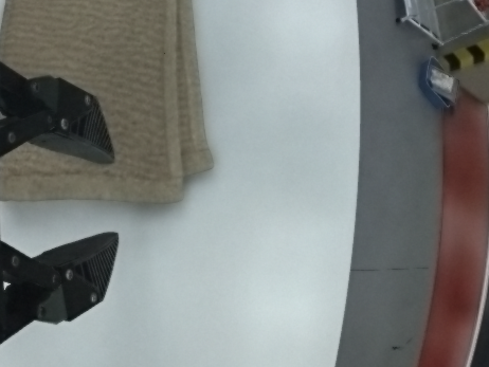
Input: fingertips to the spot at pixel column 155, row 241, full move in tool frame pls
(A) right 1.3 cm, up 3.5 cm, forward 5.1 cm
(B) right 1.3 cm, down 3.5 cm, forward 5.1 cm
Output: B
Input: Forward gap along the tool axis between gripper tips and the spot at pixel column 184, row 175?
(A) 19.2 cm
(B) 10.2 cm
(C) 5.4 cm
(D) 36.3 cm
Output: C
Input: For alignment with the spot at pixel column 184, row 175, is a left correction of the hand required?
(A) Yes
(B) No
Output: B
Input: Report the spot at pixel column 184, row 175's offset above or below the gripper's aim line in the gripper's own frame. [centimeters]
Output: up 1.8 cm
